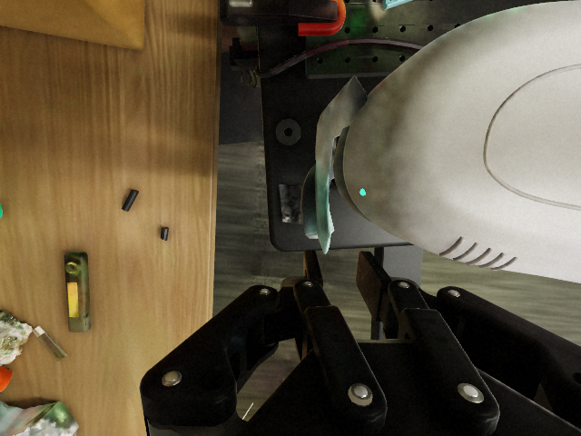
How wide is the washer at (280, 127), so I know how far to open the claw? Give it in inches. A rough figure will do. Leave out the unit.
1

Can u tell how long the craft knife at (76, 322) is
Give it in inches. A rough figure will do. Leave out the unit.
4

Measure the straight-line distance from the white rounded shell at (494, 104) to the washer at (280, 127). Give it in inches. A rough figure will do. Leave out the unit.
8

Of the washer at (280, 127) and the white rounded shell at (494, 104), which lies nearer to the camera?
white rounded shell

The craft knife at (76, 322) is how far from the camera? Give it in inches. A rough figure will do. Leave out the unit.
15

